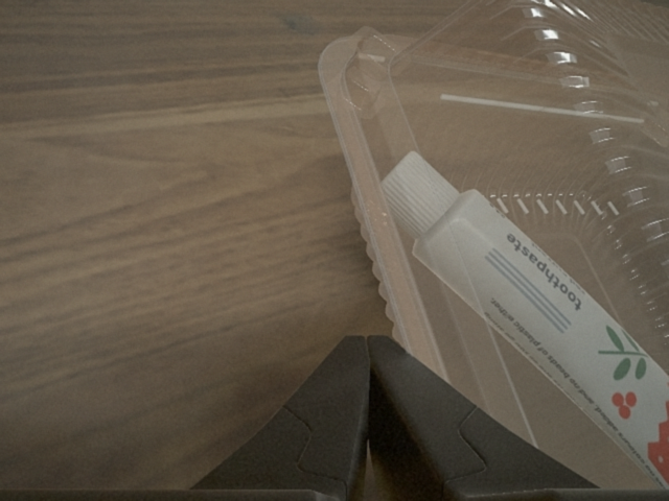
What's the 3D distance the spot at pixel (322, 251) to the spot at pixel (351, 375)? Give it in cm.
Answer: 10.4
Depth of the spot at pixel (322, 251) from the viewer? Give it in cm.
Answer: 18.7
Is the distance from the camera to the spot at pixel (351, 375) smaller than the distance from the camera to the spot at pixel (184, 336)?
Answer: yes
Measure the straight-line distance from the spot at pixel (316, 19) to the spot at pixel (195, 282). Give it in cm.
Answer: 15.0
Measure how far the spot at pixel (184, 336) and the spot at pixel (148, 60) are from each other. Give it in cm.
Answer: 10.9
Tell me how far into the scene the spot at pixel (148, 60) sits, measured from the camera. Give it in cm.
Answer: 20.2
